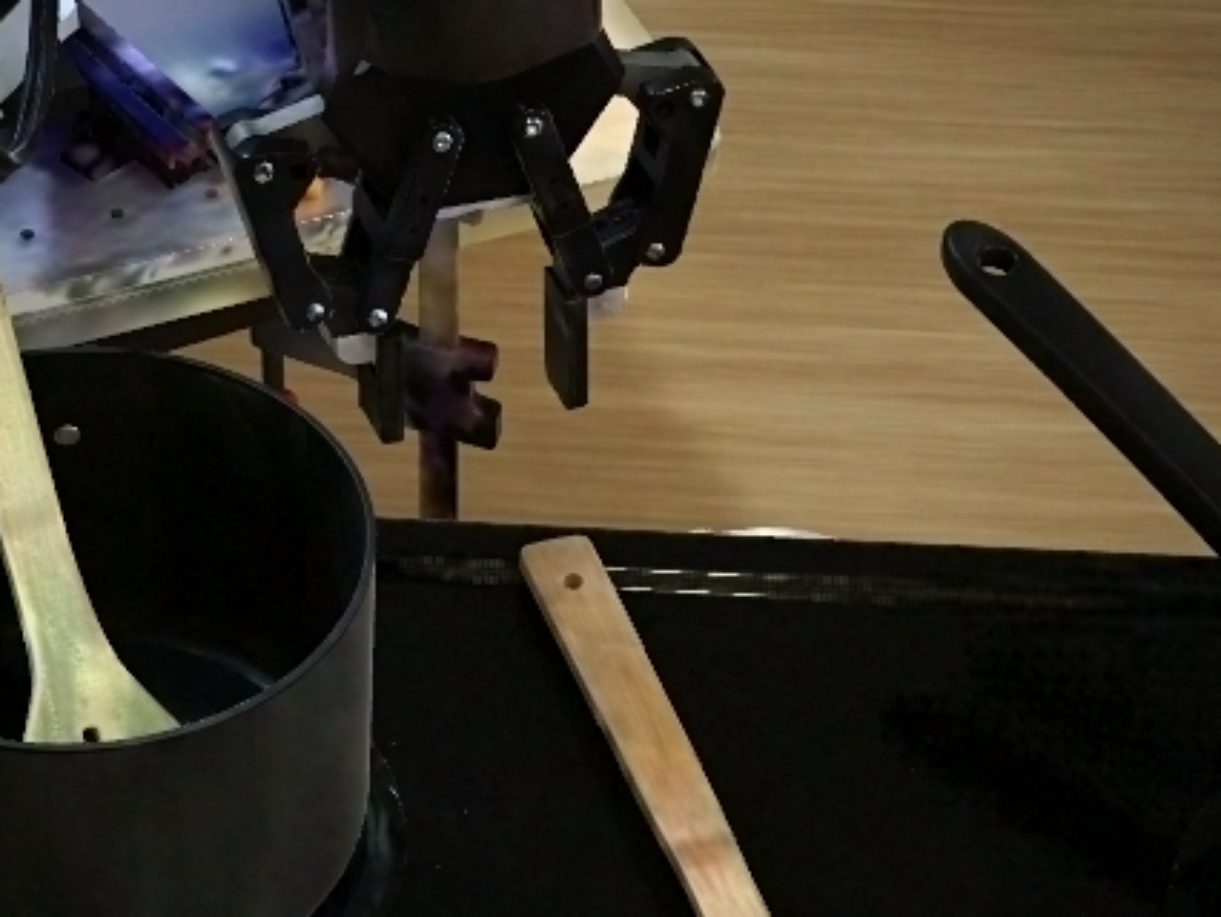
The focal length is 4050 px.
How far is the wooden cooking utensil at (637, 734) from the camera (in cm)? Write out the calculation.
Actual span ≈ 2.4 cm
Edge pixels: (610, 749), (675, 716)
Span in pixels = √((675 − 610)² + (749 − 716)²) = 73 px
Distance from the camera = focal length × actual span / span in pixels = 4050 × 2.4 / 73 = 133.2 cm
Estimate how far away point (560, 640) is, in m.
1.314
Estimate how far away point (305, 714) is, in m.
1.143
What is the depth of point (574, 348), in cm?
114.1
